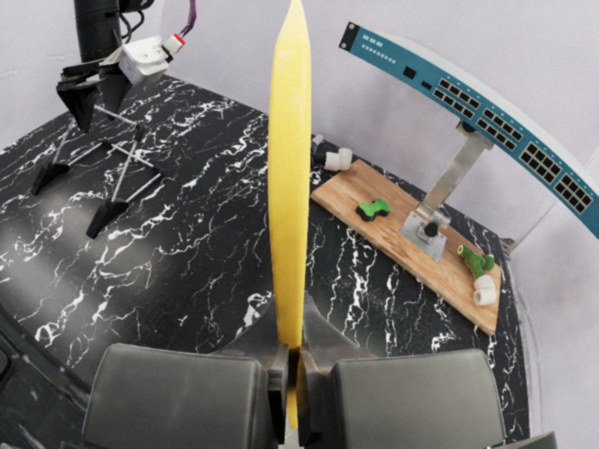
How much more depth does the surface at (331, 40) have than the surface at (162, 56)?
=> 335 millimeters
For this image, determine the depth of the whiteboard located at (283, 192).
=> 45 millimeters
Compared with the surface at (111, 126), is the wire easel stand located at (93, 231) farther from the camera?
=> no
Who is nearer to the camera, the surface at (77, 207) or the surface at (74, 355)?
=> the surface at (74, 355)
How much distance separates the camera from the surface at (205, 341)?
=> 327 millimeters
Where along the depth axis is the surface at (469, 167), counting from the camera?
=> 470 millimeters
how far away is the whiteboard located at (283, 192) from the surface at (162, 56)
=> 325 millimeters
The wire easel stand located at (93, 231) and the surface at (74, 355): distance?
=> 172 millimeters
